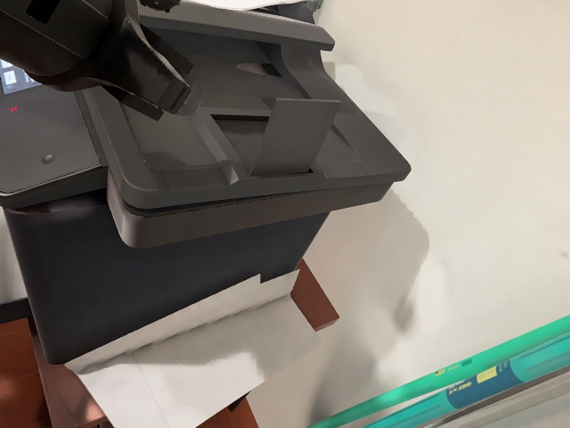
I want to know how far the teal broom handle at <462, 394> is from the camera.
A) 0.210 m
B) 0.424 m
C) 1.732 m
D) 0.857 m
B)
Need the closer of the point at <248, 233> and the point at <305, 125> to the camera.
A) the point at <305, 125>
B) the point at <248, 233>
A)
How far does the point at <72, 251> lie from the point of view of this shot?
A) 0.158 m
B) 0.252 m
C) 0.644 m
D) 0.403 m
D)
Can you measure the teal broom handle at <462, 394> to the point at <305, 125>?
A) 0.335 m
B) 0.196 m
A)
